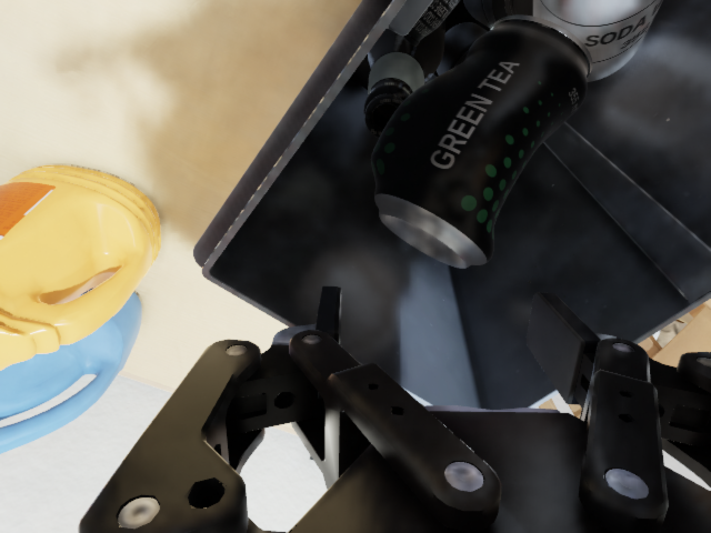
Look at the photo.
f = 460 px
Teleop here, how wide is the black can at (493,103) so I can set the jaws?
A: 28 millimeters
B: 41 millimeters
C: 61 millimeters
C
how far away is the black can at (493,103) from the camera in this shot
A: 129 millimeters
B: 274 millimeters
C: 89 millimeters
D: 188 millimeters
D
